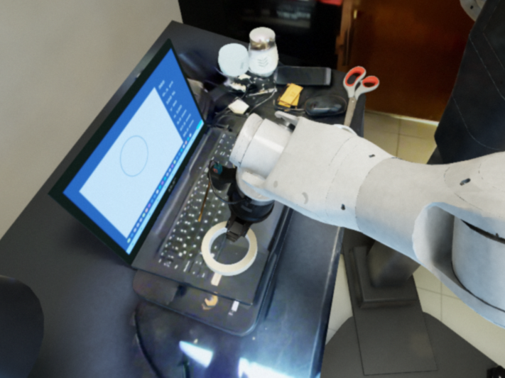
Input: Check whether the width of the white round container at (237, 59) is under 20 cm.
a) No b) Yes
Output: b
